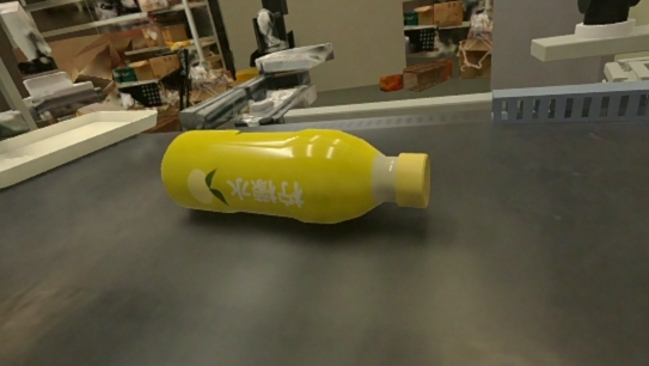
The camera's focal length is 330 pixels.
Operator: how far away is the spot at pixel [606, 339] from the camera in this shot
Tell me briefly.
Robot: Roughly 128 millimetres.
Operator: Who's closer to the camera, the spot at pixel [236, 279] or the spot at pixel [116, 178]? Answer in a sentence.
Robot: The spot at pixel [236, 279] is closer.
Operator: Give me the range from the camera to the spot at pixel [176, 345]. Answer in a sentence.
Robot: The depth is 153 millimetres.
